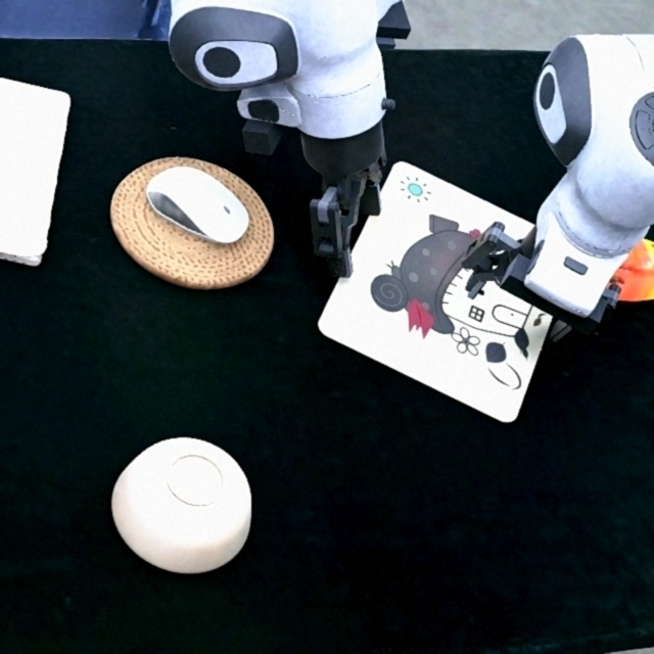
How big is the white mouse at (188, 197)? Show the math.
Real size ~ 10.0 cm
Endpoints: (154, 177), (245, 231)
Size in pixels = sqrt((245 - 154)**2 + (231 - 177)**2) = 106 px
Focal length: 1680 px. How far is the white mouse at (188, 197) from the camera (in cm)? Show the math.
Depth = focal length * real size / size in pixels = 1680 * 10.0 / 106 = 158.5 cm
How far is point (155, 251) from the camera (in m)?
1.546
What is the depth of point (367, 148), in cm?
151.0
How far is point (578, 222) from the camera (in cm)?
143.8
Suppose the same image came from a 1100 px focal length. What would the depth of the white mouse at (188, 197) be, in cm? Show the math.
Depth = focal length * real size / size in pixels = 1100 * 10.0 / 106 = 103.8 cm
